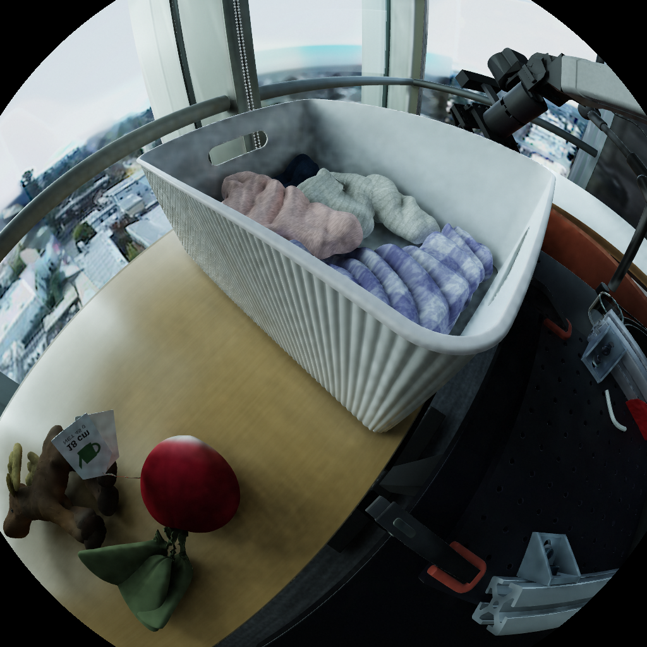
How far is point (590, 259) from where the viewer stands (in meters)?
0.34

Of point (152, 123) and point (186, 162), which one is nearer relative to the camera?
point (186, 162)

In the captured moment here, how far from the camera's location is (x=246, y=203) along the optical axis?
0.855 feet

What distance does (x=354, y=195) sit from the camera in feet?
1.05

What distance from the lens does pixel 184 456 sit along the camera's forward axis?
0.13 meters

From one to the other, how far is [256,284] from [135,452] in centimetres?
20.3

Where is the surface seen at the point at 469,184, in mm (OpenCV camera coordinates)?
(176, -168, 256)

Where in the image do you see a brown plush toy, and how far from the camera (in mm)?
[58, 462], 133 mm

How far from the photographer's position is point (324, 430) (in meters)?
0.20

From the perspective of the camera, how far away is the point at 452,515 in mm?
145

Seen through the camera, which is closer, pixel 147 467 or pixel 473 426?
pixel 147 467

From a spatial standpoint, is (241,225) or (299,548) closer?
(241,225)

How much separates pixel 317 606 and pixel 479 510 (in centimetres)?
13.8

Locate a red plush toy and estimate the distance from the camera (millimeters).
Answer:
(193, 496), 118 millimeters

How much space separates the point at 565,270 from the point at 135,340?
2.009 feet

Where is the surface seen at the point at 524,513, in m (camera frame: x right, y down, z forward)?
(0.156, 0.148, 0.125)

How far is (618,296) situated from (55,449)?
2.979 ft

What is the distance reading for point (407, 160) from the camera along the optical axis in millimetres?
296

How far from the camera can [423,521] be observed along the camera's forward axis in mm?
146
